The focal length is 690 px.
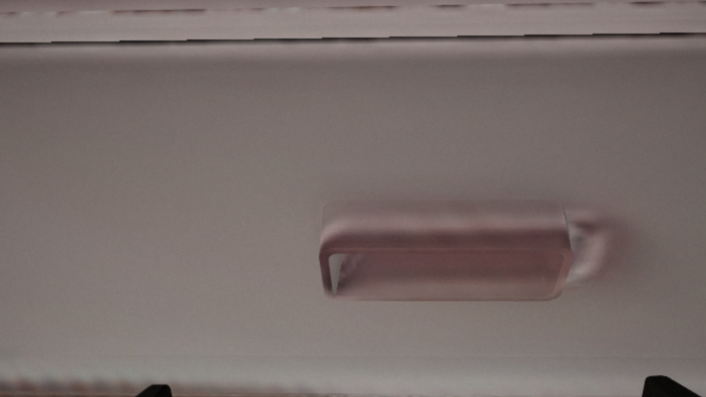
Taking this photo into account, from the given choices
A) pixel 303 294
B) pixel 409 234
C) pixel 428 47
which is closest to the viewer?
pixel 428 47

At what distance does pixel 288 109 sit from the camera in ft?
0.373

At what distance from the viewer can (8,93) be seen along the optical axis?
113 millimetres

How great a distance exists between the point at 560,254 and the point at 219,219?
0.214 feet

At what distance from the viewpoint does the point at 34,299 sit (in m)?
0.162

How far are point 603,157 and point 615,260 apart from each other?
0.033 m

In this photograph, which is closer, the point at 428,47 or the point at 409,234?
the point at 428,47

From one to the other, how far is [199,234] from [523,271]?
0.215 ft

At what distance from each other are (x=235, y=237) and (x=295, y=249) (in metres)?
0.013

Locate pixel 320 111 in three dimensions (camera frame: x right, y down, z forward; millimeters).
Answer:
(-5, -14, 114)

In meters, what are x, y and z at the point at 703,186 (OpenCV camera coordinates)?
(0.063, -0.002, 0.125)

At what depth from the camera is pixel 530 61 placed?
0.343 ft

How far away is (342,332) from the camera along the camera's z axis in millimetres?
170

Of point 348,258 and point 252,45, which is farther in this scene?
point 348,258

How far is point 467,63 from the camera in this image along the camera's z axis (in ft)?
0.345

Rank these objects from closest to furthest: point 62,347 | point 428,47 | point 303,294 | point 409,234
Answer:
point 428,47, point 409,234, point 303,294, point 62,347

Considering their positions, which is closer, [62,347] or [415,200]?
[415,200]

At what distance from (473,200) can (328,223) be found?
0.027 meters

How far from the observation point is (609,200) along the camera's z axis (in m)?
0.129

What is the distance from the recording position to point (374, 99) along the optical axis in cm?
11.1

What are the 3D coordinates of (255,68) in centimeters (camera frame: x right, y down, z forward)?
(-1.5, -2.0, 10.7)

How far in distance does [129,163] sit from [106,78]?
0.020 metres

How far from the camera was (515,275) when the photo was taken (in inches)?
5.41
